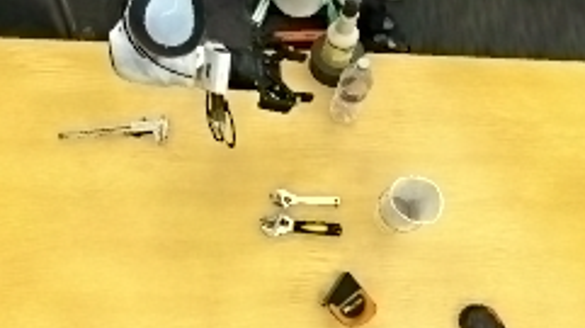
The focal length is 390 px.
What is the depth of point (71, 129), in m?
0.866
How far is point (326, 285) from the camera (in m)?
0.775
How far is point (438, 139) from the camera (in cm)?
89.9
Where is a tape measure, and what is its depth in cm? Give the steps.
Position in the image: (341, 307)
Opposite edges: (332, 286), (366, 320)
Span in pixels = √((366 - 332)² + (320 - 286)²) = 48 px
Physical span ≈ 8.5 cm
Distance = focal length × physical span / span in pixels = 390 × 8.5 / 48 = 69.1 cm
